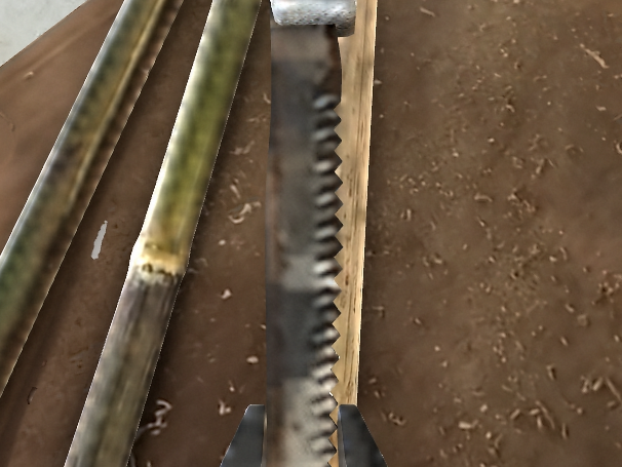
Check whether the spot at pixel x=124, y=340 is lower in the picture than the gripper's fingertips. no
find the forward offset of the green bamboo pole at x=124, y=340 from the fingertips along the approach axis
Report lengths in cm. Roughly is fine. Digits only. 8
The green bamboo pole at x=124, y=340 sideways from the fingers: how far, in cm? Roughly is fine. 8 left
